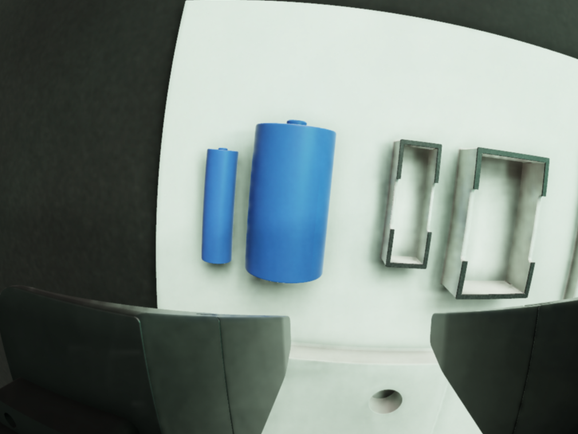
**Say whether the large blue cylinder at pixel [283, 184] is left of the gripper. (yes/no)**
yes

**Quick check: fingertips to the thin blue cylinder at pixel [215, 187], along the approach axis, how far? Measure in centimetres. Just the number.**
3.9

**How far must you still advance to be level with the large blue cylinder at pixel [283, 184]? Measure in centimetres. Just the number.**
2.1

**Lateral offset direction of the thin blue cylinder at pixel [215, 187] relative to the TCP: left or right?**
left

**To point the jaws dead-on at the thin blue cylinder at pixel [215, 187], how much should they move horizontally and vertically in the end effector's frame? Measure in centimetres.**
5.8 to the left / 4.4 up

